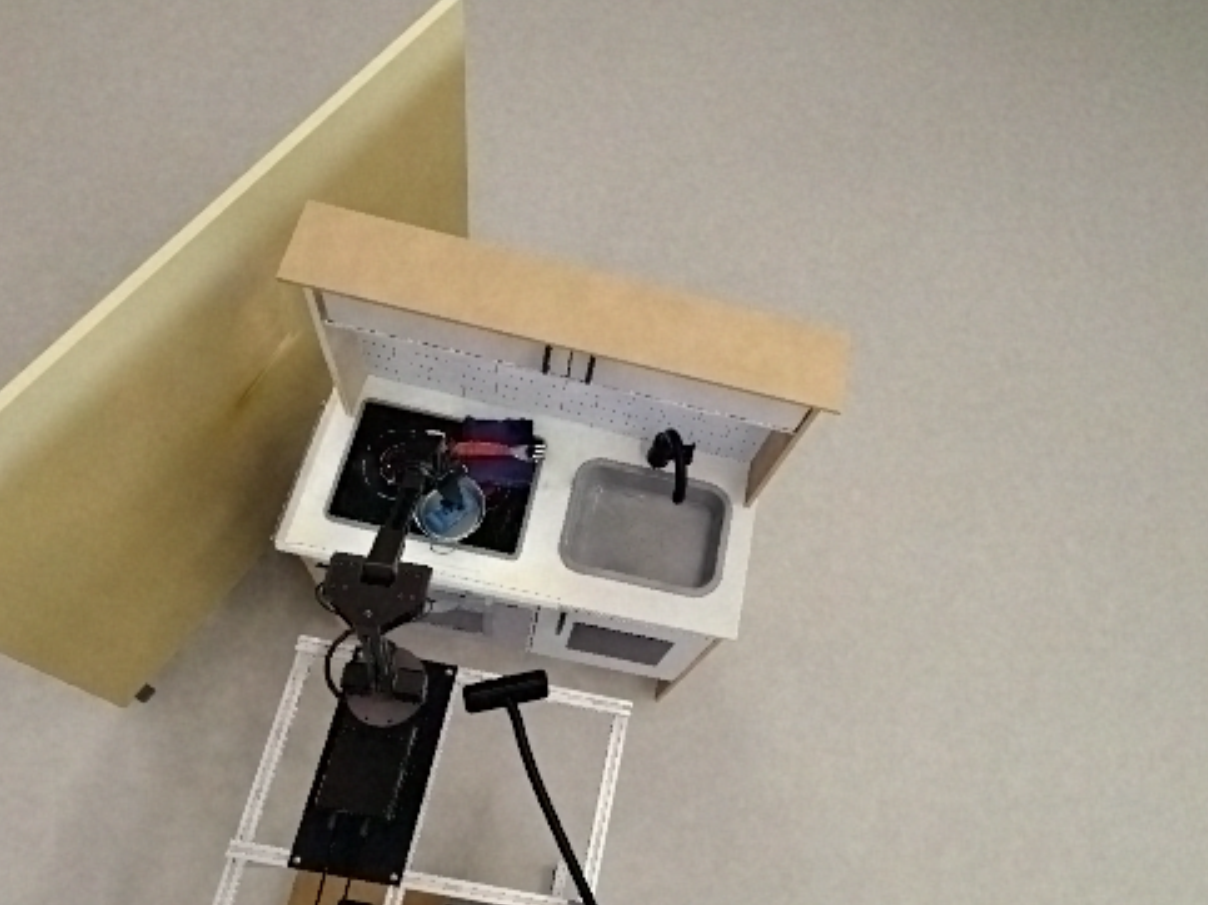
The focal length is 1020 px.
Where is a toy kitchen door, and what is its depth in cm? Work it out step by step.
Location: (656, 646)
Edges: (535, 627), (692, 660)
Apparent size = sqrt((692 - 535)^2 + (660 - 627)^2) = 160 px
Actual size: about 26.3 cm
Depth = focal length * actual size / apparent size = 1020 * 26.3 / 160 = 167.7 cm
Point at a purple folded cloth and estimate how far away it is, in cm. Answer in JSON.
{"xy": [486, 473], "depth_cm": 148.9}
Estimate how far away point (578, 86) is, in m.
2.692
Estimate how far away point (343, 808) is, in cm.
125.1
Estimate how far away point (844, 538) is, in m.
2.321
